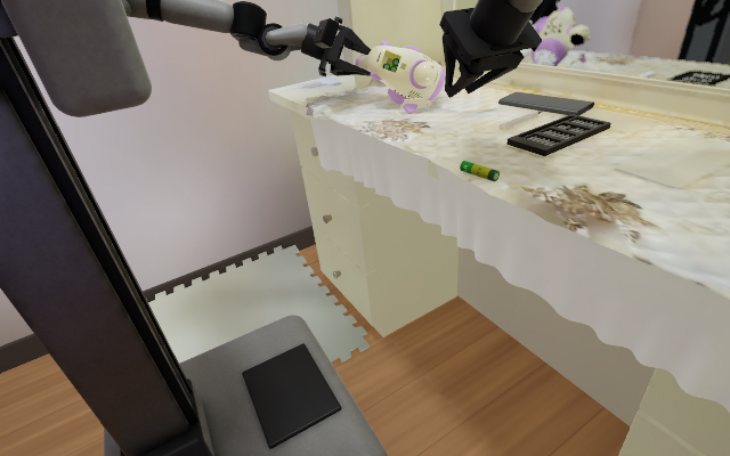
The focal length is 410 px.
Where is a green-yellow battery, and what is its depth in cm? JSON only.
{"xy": [476, 169], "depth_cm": 49.8}
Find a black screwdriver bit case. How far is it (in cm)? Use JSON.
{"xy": [520, 141], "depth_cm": 56.2}
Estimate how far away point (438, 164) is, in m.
0.55
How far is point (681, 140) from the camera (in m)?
0.54
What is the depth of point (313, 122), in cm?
83.5
